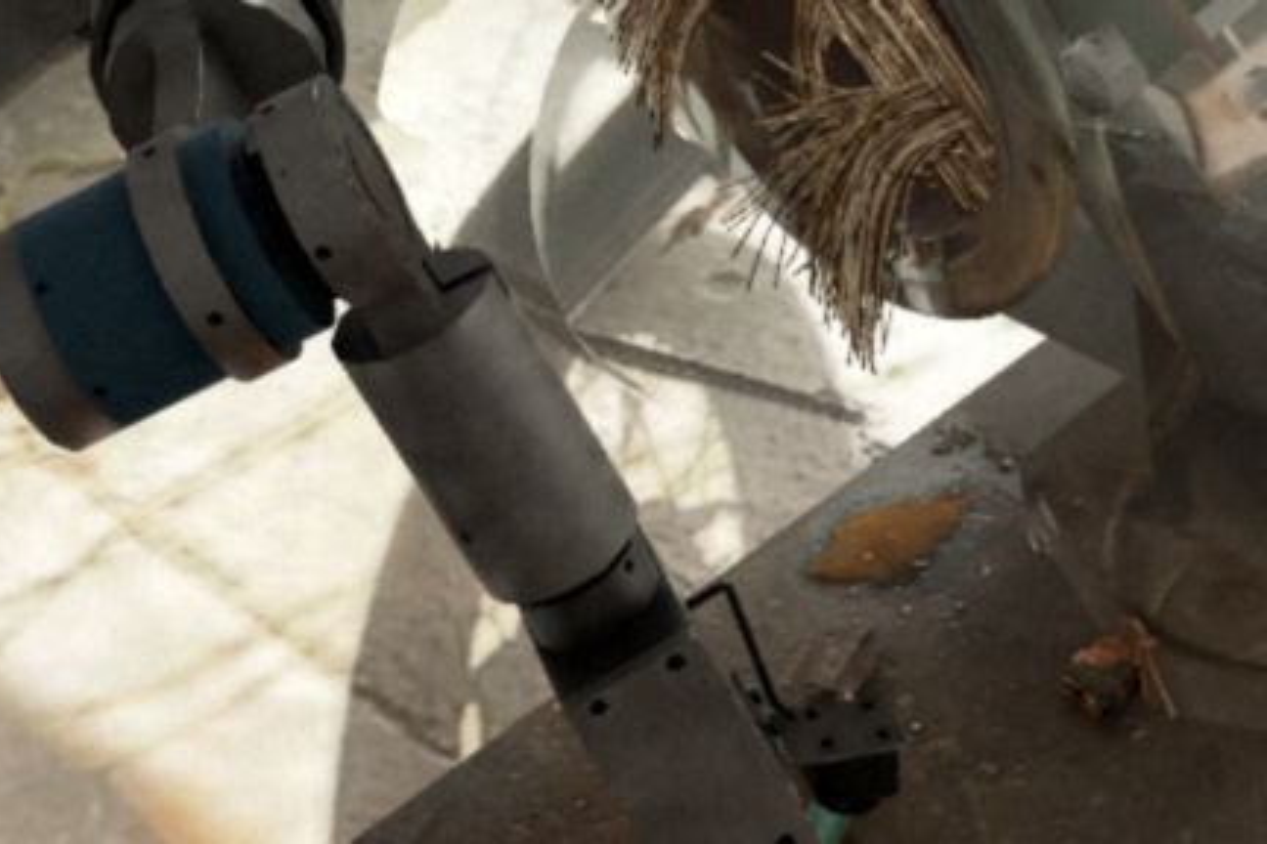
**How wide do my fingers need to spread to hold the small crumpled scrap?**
0.02 meters.

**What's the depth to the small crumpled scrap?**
1.30 meters.

